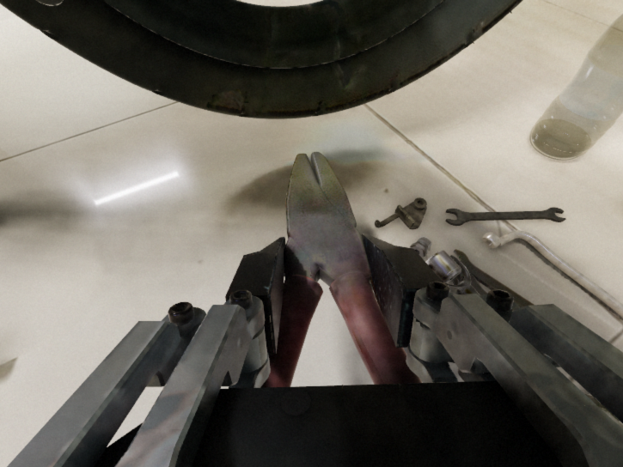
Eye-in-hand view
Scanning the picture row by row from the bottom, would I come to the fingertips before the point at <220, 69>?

yes

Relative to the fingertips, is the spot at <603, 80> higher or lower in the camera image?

higher

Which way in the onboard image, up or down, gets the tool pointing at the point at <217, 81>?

up

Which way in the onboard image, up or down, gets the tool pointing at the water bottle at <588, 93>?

up

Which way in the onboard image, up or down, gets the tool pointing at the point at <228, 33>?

up

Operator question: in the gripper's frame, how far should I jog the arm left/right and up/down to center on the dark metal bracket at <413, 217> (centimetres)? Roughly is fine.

10 to the right; 4 down

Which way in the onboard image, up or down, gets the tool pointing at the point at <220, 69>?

up

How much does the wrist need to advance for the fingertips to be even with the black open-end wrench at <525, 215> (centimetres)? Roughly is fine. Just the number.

15

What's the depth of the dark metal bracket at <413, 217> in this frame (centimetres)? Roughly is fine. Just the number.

29

